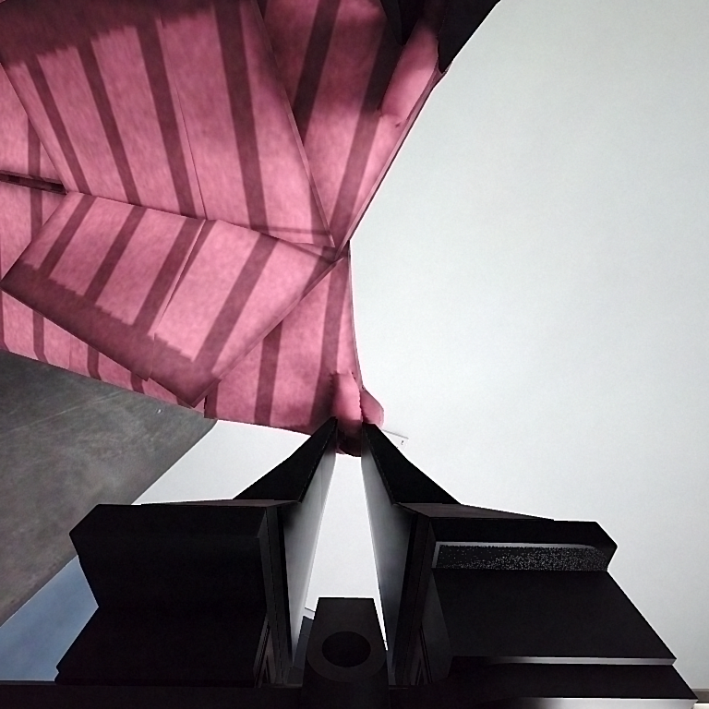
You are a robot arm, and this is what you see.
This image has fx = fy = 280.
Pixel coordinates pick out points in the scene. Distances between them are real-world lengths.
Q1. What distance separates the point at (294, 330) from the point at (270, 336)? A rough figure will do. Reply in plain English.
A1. My estimate is 1 cm.

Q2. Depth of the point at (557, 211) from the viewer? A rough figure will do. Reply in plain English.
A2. It's roughly 49 cm from the lens.

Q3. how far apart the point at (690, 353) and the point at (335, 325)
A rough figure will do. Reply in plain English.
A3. 74 cm or so.

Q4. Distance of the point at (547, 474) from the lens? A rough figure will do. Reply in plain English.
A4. Close to 69 cm.

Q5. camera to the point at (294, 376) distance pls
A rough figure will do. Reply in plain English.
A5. It's 13 cm away.

